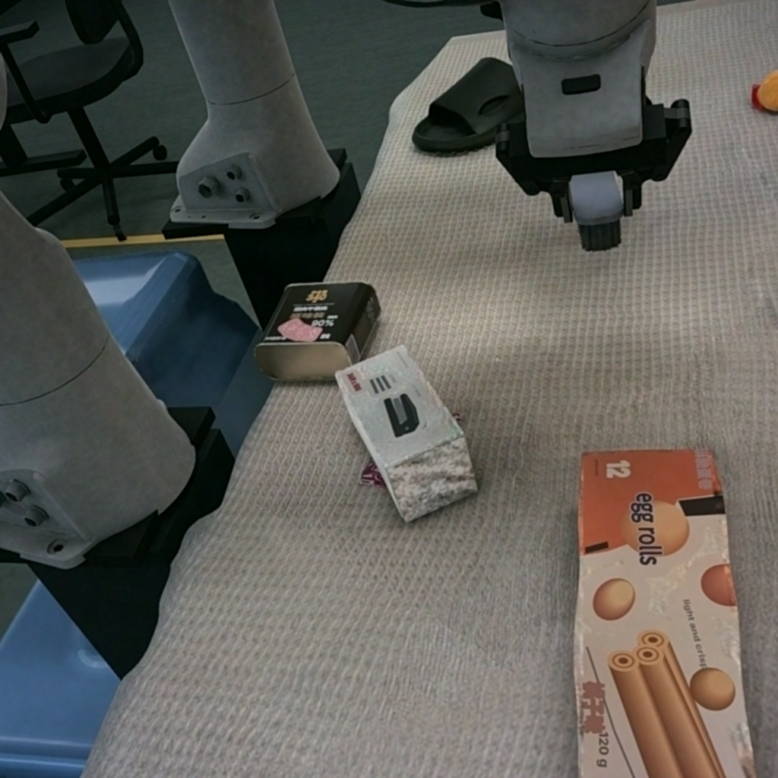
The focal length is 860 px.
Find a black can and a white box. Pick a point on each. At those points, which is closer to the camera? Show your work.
Black can: pixel (339, 326), depth ≈ 77.6 cm
White box: pixel (395, 421), depth ≈ 64.2 cm
Compare the depths: 64.2 < 77.6
Closer to the camera: white box
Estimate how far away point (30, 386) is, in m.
0.61
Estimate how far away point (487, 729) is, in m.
0.51
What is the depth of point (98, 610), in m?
0.77
